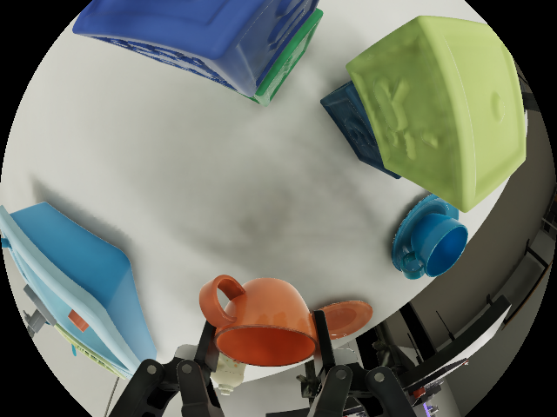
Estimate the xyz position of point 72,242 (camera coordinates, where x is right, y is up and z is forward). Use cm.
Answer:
(-23.1, -3.9, 12.4)

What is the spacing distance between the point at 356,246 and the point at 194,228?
148 mm

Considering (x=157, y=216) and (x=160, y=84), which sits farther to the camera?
(x=157, y=216)

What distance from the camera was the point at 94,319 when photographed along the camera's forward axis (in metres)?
0.082

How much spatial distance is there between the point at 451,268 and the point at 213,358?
1.929 meters

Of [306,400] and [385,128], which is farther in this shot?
[306,400]

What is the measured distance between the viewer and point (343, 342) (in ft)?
0.840

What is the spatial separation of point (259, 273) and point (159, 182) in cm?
12.4

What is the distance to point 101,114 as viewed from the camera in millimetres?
107

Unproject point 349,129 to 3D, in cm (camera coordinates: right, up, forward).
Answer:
(4.4, 4.9, 10.7)

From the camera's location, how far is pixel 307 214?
0.501 feet

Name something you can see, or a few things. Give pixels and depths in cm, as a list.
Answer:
- light green block (459, 142): 3.0 cm
- dark blue block (344, 105): 9.0 cm
- orange cup (284, 324): 7.8 cm
- blue toy sink (116, 347): 10.6 cm
- blue cup (434, 241): 12.1 cm

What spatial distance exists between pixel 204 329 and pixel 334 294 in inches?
6.11

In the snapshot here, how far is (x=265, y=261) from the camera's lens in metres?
0.172

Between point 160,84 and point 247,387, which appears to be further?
point 247,387

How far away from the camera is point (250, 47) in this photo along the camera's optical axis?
0.033m

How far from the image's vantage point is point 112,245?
16.4 cm

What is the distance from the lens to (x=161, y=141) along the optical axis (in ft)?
0.408
